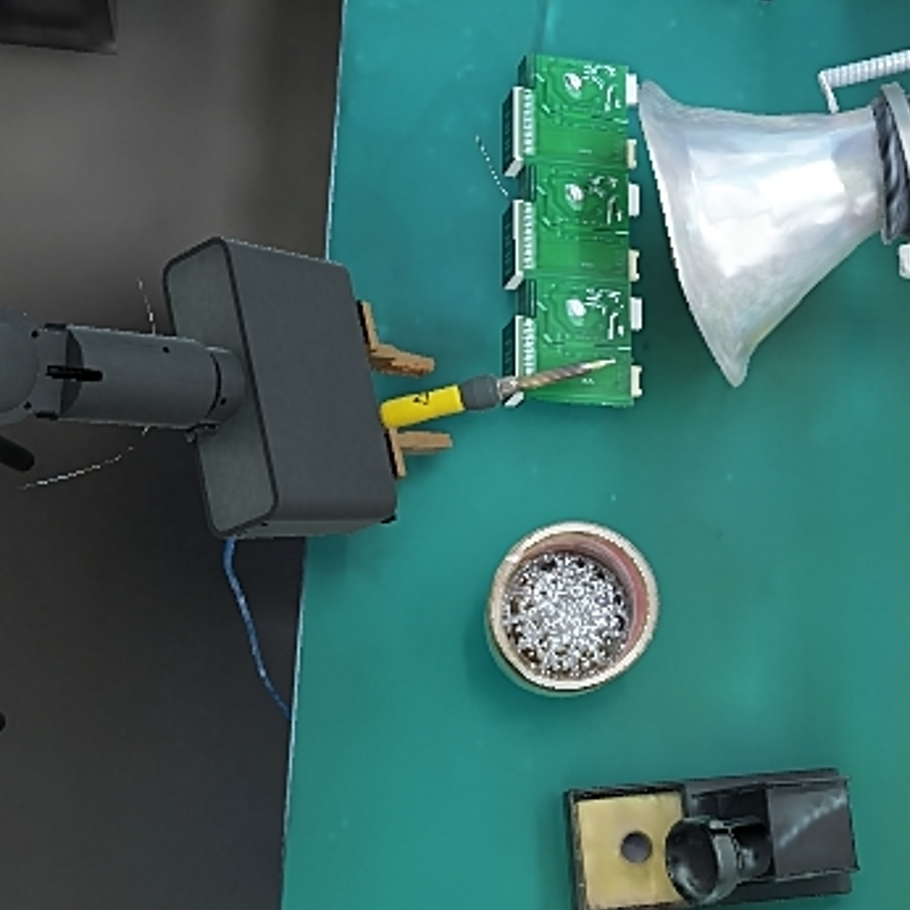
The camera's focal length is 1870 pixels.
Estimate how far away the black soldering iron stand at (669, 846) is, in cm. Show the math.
Actual size ≈ 15.1 cm
Edge pixels: (568, 855), (852, 830)
Size in pixels = √((852 - 568)² + (855 - 830)²) = 285 px
Depth = focal length × actual size / size in pixels = 1870 × 15.1 / 285 = 99.1 cm
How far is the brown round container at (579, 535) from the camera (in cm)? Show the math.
Actual size ≈ 9.7 cm
Edge pixels: (504, 673), (633, 544)
Size in pixels = √((633 - 504)² + (673 - 544)²) = 182 px
Depth = focal length × actual size / size in pixels = 1870 × 9.7 / 182 = 99.7 cm
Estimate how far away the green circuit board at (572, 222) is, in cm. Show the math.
Actual size ≈ 21.1 cm
Edge pixels: (572, 57), (572, 404)
Size in pixels = 404 - 57 = 347 px
Depth = focal length × actual size / size in pixels = 1870 × 21.1 / 347 = 113.7 cm
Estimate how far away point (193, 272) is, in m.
0.914
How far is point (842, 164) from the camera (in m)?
0.976
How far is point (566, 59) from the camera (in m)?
1.103
